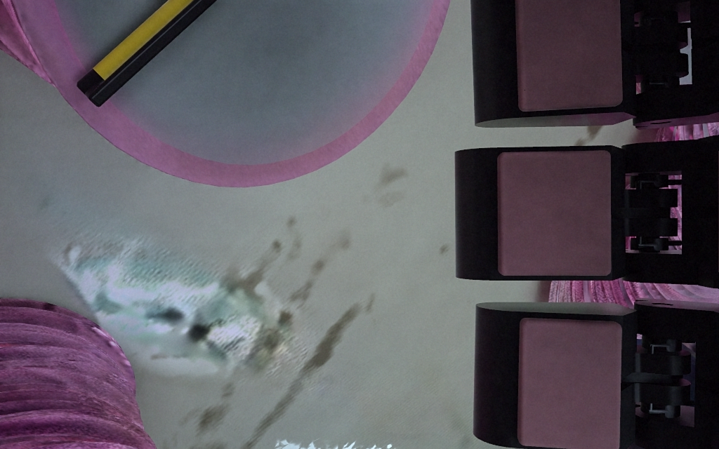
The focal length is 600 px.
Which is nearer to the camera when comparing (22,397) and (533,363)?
(533,363)

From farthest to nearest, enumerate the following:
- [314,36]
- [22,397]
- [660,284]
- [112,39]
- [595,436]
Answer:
[660,284] > [22,397] > [314,36] > [112,39] > [595,436]

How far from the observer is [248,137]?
225mm

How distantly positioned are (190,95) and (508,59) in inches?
4.86

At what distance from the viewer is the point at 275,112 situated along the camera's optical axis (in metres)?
0.226

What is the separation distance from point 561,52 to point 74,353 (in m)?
0.308

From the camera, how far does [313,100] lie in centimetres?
23.4

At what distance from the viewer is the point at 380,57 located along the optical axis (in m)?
0.243

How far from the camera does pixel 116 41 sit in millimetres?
181

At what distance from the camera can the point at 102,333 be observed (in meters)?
0.360

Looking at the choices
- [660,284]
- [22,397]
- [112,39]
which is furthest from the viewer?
[660,284]

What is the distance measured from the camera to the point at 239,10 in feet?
0.652

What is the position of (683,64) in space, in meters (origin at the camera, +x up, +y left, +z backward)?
(0.032, -0.064, -0.118)

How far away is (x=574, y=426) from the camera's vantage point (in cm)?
10.9

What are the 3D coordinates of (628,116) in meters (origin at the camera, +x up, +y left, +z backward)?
(0.022, -0.054, -0.120)

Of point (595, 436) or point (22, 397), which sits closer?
point (595, 436)

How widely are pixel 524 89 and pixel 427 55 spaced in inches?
5.96

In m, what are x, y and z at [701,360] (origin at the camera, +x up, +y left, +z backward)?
(-0.026, -0.064, -0.112)

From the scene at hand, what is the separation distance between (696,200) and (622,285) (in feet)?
1.639

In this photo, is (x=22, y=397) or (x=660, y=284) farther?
(x=660, y=284)

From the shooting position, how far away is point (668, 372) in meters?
0.115

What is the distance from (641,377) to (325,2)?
0.532ft
